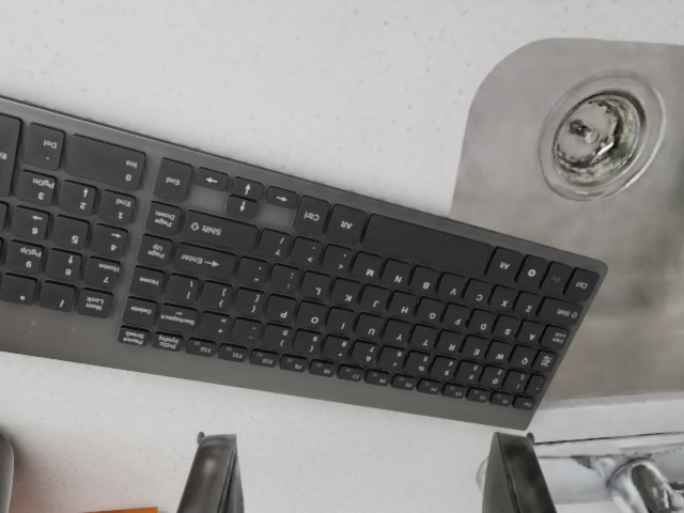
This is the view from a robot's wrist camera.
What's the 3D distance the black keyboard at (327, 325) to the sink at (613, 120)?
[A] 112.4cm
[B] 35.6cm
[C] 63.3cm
[B] 35.6cm

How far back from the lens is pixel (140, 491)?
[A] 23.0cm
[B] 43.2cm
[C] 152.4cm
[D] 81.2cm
[B] 43.2cm

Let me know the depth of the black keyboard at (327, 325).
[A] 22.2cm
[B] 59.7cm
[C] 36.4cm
[C] 36.4cm

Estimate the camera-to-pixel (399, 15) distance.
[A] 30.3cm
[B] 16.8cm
[A] 30.3cm

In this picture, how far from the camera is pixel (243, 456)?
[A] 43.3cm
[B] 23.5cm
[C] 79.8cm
[A] 43.3cm

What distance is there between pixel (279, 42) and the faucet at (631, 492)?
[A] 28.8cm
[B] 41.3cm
[B] 41.3cm

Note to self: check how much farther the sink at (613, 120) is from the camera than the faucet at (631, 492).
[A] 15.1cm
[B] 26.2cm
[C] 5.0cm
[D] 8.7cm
[D] 8.7cm

